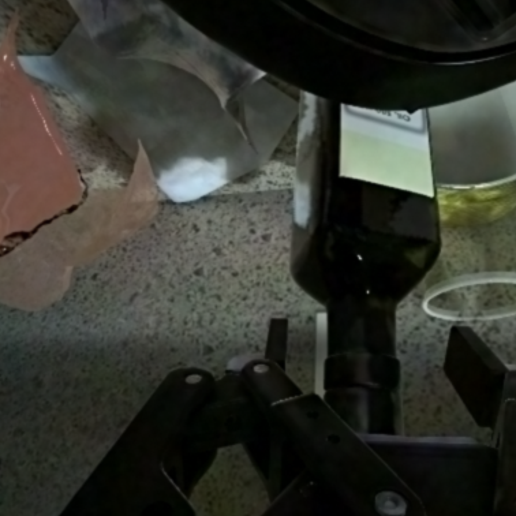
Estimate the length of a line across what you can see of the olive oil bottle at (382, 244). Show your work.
Actual size: about 6.5 cm
Edge pixels: (290, 238), (442, 248)
Size in pixels = sqrt((442 - 290)^2 + (248 - 238)^2) = 152 px
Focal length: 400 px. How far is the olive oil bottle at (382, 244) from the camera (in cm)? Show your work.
Depth = focal length * actual size / size in pixels = 400 * 6.5 / 152 = 17.1 cm
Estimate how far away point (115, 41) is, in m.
0.226
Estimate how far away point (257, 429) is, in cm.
11.8
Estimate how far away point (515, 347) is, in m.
0.343
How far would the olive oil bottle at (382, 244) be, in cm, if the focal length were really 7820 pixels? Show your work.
Depth = focal length * actual size / size in pixels = 7820 * 6.5 / 152 = 334.4 cm
